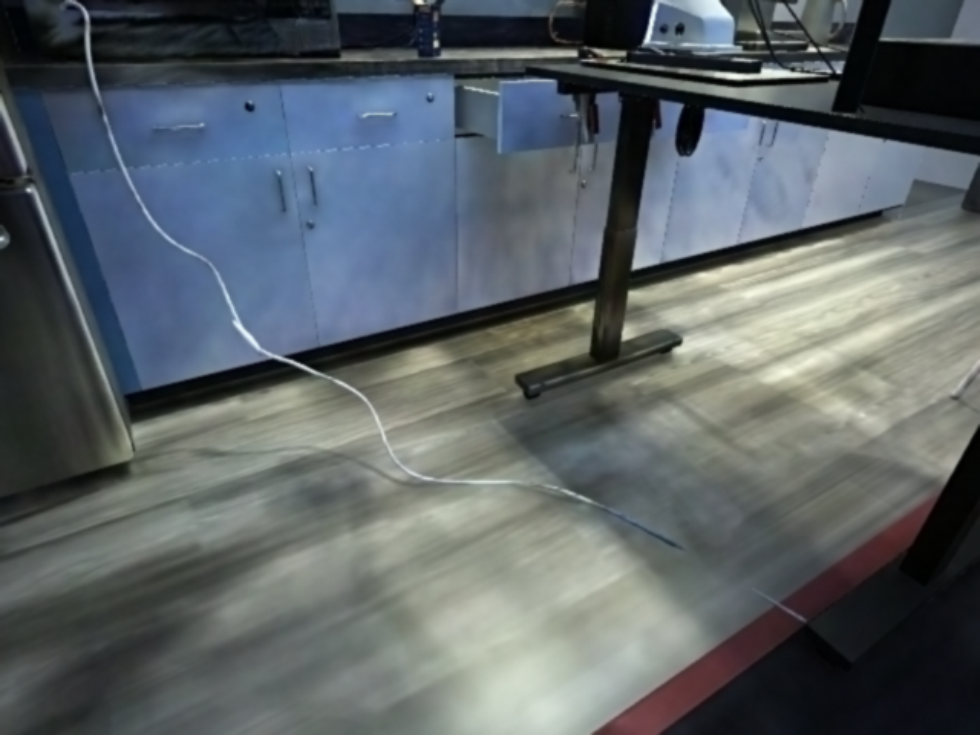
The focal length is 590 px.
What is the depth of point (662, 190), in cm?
228.0
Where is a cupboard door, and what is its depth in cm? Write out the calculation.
Location: (398, 227)
Edges: (371, 147), (390, 328)
Apparent span = sqrt((390 - 371)**2 + (328 - 147)**2) = 182 px
True span ~ 55.8 cm
Depth = focal length * true span / apparent span = 590 * 55.8 / 182 = 180.9 cm
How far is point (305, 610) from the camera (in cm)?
111.1
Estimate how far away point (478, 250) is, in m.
1.952
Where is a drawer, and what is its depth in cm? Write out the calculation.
Location: (348, 121)
Edges: (283, 116), (454, 107)
Apparent span = sqrt((454 - 283)**2 + (116 - 107)**2) = 171 px
True span ~ 48.1 cm
Depth = focal length * true span / apparent span = 590 * 48.1 / 171 = 166.0 cm
